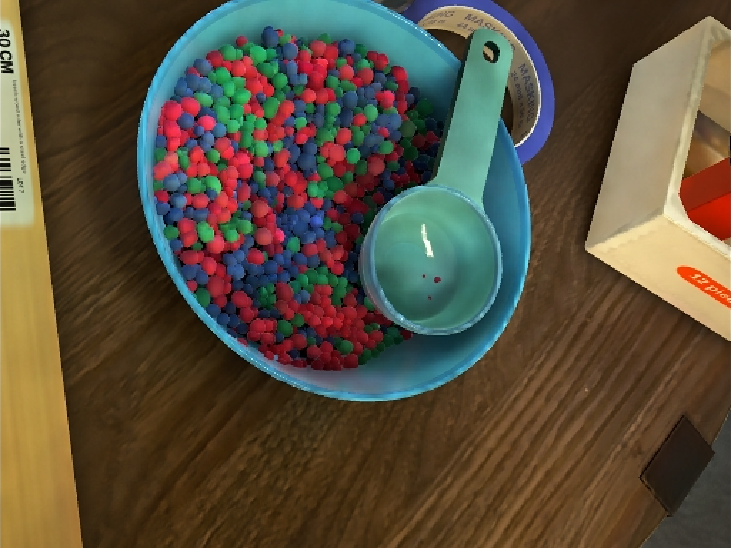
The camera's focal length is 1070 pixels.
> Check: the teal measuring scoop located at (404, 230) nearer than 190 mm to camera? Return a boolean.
False
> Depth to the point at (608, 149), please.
That's 595 mm.
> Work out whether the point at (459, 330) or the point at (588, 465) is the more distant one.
It would be the point at (588, 465).
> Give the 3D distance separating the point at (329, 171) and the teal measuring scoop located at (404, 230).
Around 42 mm, point to point.
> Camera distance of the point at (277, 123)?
That's 446 mm.
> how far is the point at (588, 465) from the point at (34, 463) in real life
I get 267 mm.
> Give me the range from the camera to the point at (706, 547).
The camera is 1401 mm from the point at (706, 547).
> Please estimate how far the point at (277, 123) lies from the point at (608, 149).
228 mm or so.
